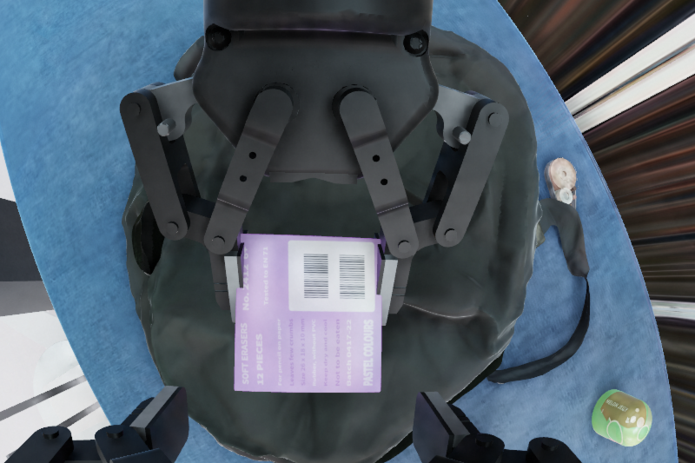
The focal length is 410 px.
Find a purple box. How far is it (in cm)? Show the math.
Pixel: (305, 321)
Opposite edges: (307, 235), (307, 392)
Span in pixels = 392 - 235 = 157 px
Actual span ~ 6.6 cm
Depth = focal length * actual span / span in pixels = 410 * 6.6 / 157 = 17.2 cm
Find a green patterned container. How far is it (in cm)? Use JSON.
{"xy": [604, 406], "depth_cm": 34.5}
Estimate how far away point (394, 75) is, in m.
0.117
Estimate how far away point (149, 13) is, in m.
0.355
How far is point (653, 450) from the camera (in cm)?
36.3
